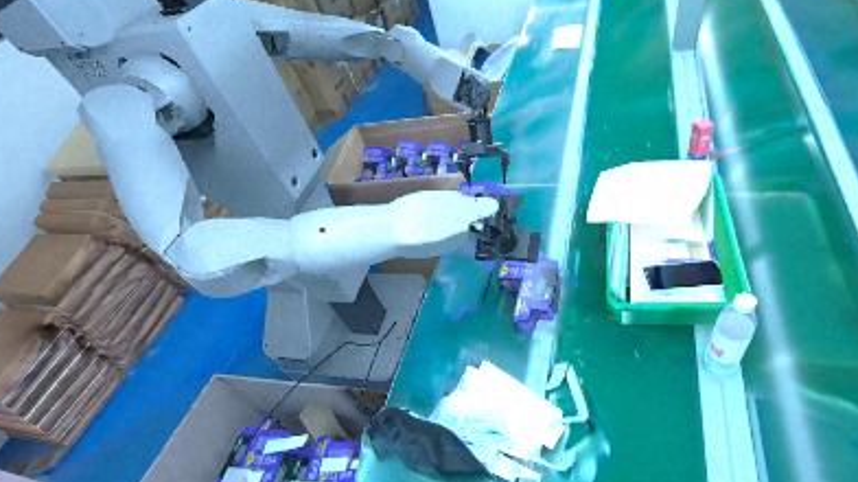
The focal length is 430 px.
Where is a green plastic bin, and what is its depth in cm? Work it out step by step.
Location: (624, 266)
Endpoints: (606, 275), (737, 241)
Apparent size = √((737 - 606)² + (275 - 241)²) = 135 px
Actual size ≈ 28.5 cm
Distance = focal length × actual size / apparent size = 430 × 28.5 / 135 = 90.8 cm
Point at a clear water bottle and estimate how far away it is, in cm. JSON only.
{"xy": [743, 310], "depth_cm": 69.8}
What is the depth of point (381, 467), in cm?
77.0
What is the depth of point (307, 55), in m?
1.18
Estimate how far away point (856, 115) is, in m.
1.25
